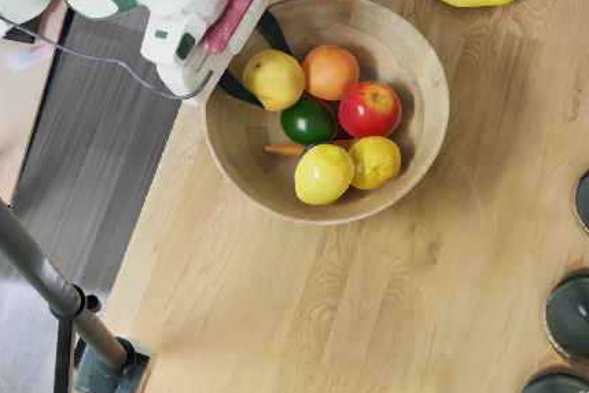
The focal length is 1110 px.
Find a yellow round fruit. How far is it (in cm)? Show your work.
Pixel: (272, 70)
Edges: (253, 57), (296, 100)
Size in the image = √((296 - 253)² + (100 - 57)²) = 61 px
Real size ≈ 8.0 cm
Depth = focal length · real size / size in the image = 1110 · 8.0 / 61 = 145.6 cm
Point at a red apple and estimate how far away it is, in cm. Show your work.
Pixel: (371, 113)
Edges: (337, 113), (400, 106)
Size in the image = √((400 - 337)² + (113 - 106)²) = 63 px
Real size ≈ 8.1 cm
Depth = focal length · real size / size in the image = 1110 · 8.1 / 63 = 142.7 cm
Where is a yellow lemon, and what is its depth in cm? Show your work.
Pixel: (331, 166)
Edges: (324, 144), (324, 203)
Size in the image = 203 - 144 = 59 px
Real size ≈ 7.5 cm
Depth = focal length · real size / size in the image = 1110 · 7.5 / 59 = 141.1 cm
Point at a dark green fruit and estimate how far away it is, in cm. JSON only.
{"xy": [319, 122], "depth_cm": 145.7}
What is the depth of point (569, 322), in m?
1.415
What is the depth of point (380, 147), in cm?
140.2
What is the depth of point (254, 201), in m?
1.403
